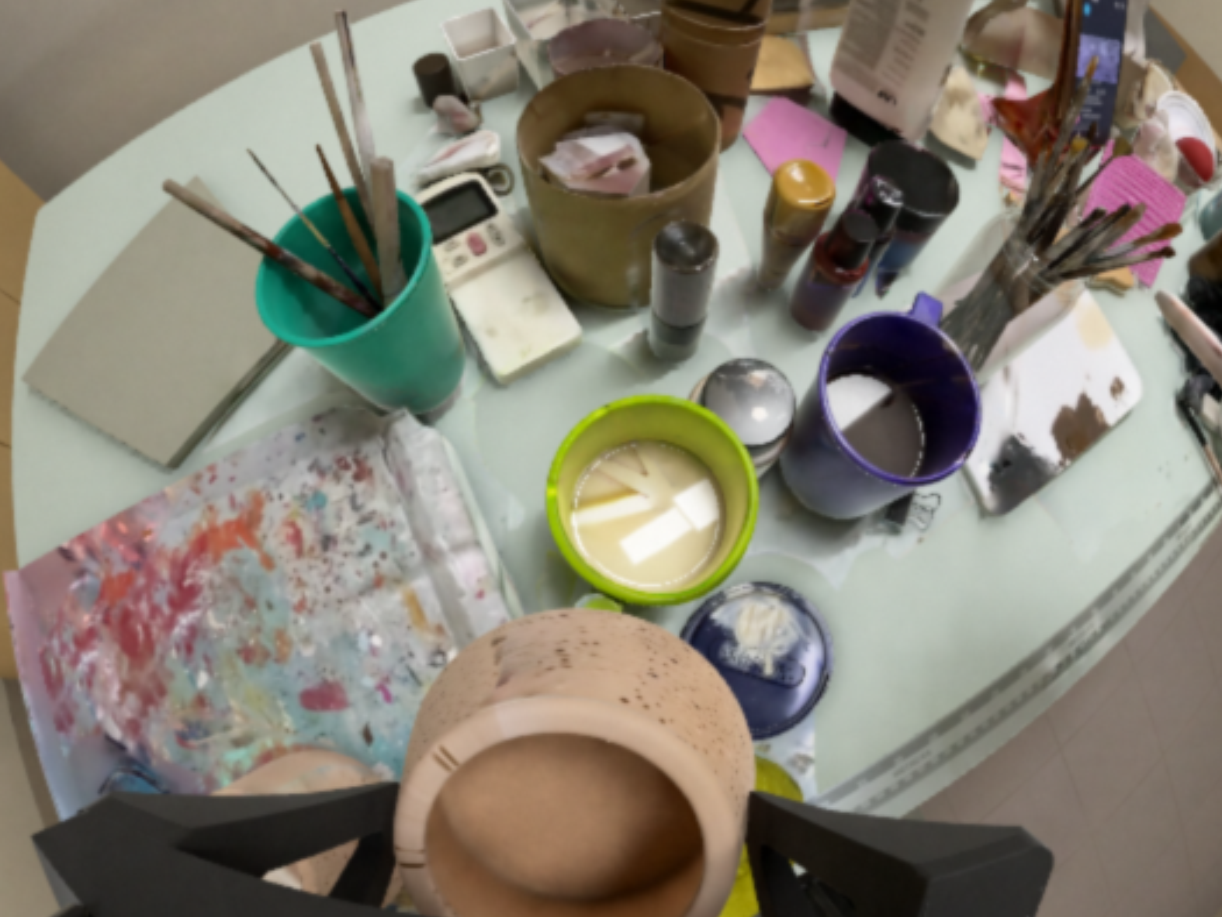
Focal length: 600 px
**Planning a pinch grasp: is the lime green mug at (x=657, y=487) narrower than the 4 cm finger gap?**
no

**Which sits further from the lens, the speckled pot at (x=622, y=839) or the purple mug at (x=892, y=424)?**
the purple mug

